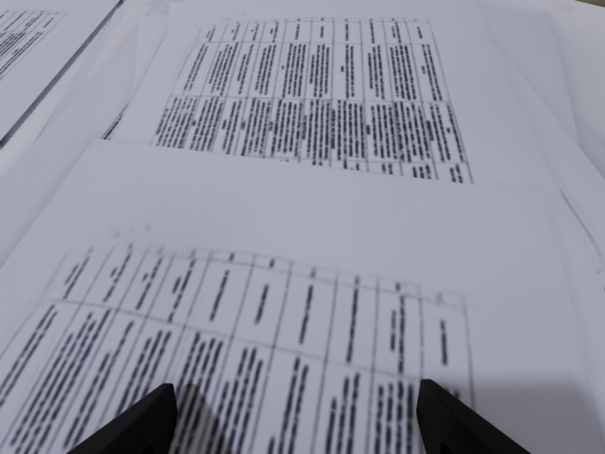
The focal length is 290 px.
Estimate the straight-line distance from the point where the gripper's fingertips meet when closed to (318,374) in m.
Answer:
0.010

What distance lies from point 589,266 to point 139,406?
0.519 feet

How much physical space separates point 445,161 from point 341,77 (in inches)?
3.13

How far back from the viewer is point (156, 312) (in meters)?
0.108

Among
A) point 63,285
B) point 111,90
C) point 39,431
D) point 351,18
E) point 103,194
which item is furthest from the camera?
point 351,18

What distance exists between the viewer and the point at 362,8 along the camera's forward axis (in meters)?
0.211

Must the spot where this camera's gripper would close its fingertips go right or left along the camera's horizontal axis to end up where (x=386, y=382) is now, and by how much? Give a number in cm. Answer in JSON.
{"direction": "right", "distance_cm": 2.9}

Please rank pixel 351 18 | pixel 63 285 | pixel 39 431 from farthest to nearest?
1. pixel 351 18
2. pixel 63 285
3. pixel 39 431

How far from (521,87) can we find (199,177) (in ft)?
0.599

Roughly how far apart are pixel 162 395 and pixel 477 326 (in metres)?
0.102

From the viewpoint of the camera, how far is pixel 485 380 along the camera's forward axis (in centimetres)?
9.3

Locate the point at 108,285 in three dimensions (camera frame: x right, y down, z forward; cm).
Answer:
(-7.5, 2.3, 11.3)

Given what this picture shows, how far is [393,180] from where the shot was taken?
0.435 feet

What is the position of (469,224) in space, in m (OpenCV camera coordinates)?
(0.068, -0.001, 0.120)

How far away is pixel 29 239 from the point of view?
125 mm

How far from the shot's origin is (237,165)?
0.460 ft

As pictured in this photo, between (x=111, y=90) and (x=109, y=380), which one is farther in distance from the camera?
(x=111, y=90)

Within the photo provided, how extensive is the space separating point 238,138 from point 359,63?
0.295 feet

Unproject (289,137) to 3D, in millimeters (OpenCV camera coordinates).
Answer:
(-7, -46, 150)

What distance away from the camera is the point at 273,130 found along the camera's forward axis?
15.3 cm

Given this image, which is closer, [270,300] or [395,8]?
[270,300]

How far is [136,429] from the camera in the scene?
0.227 ft

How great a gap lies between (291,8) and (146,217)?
187 mm

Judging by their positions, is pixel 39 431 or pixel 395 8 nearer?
pixel 39 431

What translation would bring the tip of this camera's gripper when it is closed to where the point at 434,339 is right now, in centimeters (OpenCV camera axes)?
(4.7, -1.4, 1.0)

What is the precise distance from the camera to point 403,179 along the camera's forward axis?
0.435 ft
